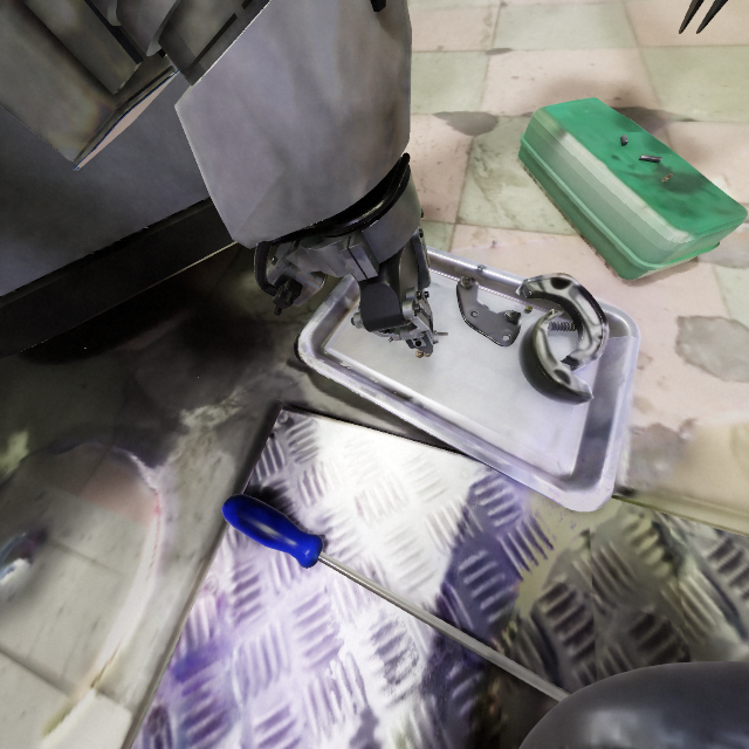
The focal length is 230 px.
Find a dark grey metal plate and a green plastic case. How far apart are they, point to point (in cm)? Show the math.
Dark grey metal plate: pixel (502, 328), depth: about 25.5 cm
Green plastic case: pixel (626, 221), depth: about 25.5 cm
Difference in the image plane: about 18.0 cm
Depth difference = 25.5 - 25.5 = 0.0 cm
Distance = sqrt(difference in the image plane^2 + depth difference^2) = sqrt(18.0^2 + 0.0^2) = 18.0 cm
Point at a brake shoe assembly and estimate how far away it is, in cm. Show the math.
Position in the image: (535, 350)
Opposite edges: (561, 272), (564, 404)
Apparent size = sqrt((564 - 561)^2 + (404 - 272)^2) = 132 px
True size: about 13.1 cm
Depth = focal length * true size / apparent size = 230 * 13.1 / 132 = 22.8 cm
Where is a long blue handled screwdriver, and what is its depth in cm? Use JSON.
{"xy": [239, 516], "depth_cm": 18.7}
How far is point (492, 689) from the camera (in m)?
0.157
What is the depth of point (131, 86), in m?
0.076
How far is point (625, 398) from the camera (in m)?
0.208
